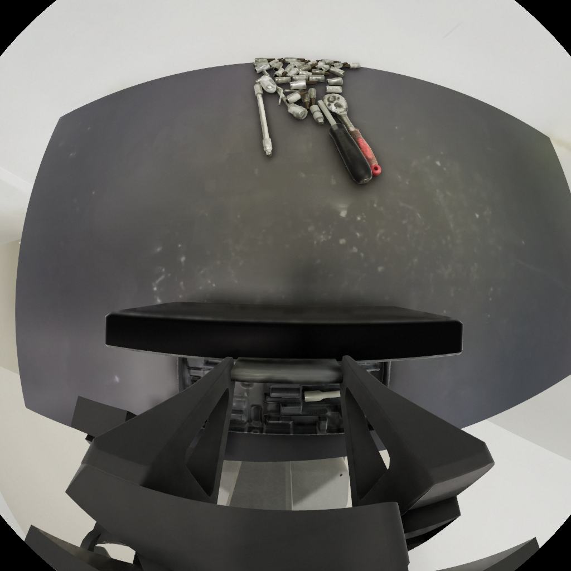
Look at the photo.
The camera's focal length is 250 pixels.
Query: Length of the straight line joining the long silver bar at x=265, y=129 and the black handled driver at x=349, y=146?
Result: 0.111m
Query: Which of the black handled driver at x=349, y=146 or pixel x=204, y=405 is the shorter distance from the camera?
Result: pixel x=204, y=405
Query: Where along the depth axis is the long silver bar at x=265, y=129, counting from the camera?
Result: 0.282m
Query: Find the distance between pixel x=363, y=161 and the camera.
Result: 0.261m
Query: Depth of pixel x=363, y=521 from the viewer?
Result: 0.030m
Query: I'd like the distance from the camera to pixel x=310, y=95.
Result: 0.289m
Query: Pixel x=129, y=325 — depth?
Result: 0.125m
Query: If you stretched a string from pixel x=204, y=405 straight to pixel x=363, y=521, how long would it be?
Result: 0.059m
